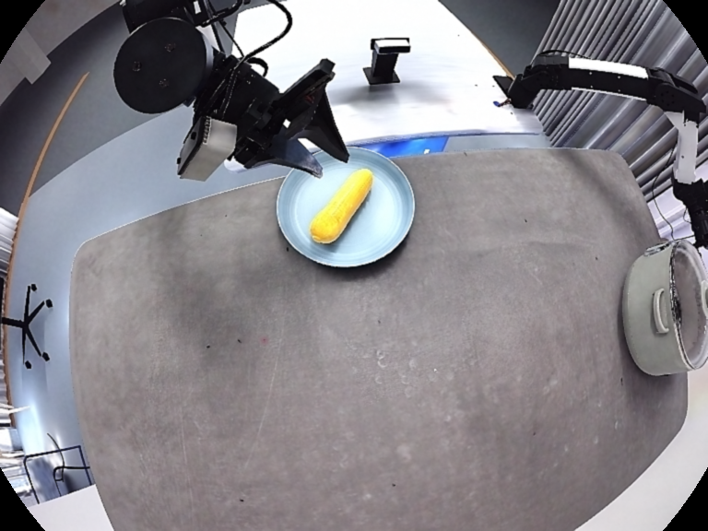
**Of pixel <131, 407> and pixel <468, 94>, which is a longer way from the camera? Answer in a sentence.**
Between pixel <468, 94> and pixel <131, 407>, the one that lies farther from the camera is pixel <468, 94>.

**If I'm looking through this camera, how far away is the yellow vegetable seen at <325, 221>? Answer in a sentence.**
The yellow vegetable seen at <325, 221> sits 358 millimeters from the camera.

**In terms of distance from the camera, does pixel <471, 128> exceed the green steamer seen at <649, 288>? Yes or no?**
yes

**in the picture how much farther away pixel <575, 171> is than pixel <423, 502>
Answer in a sentence.**
The range offset of pixel <575, 171> beyond pixel <423, 502> is 158 millimeters.

**Find the distance between pixel <209, 423> and the camera. Answer in a sentence.**
The depth at pixel <209, 423> is 320 millimeters.

**Judge whether pixel <446, 462> lies more than 700 millimeters away from the camera. Yes or no?**
no

**The yellow vegetable seen at <325, 221> from pixel <471, 128>, distance? Answer in a sentence.**
The straight-line distance between the yellow vegetable seen at <325, 221> and pixel <471, 128> is 351 millimeters.

